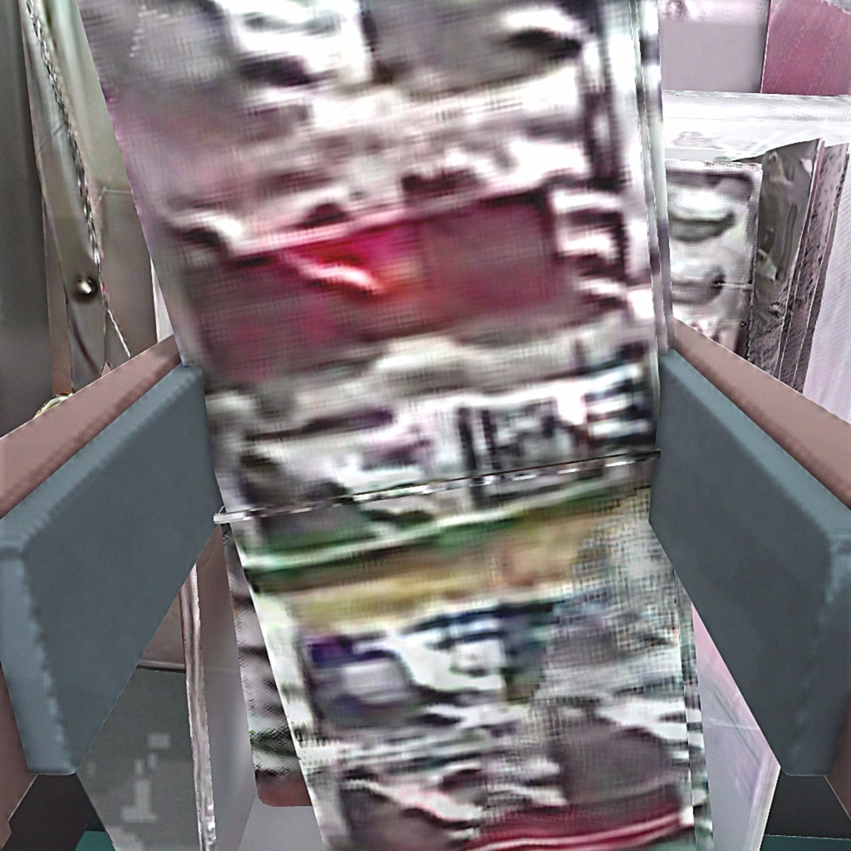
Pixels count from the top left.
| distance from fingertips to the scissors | 7.6 in |
